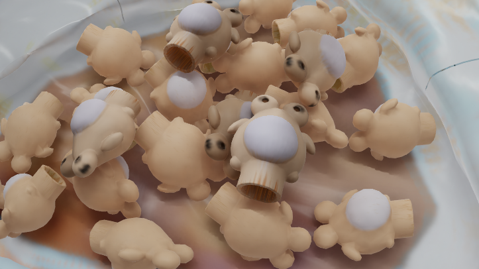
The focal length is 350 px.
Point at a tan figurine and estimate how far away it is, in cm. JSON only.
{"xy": [311, 52], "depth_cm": 14.3}
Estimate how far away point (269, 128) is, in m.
0.13
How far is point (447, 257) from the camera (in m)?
0.15
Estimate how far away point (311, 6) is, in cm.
17.7
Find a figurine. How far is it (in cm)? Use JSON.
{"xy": [409, 124], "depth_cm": 14.9}
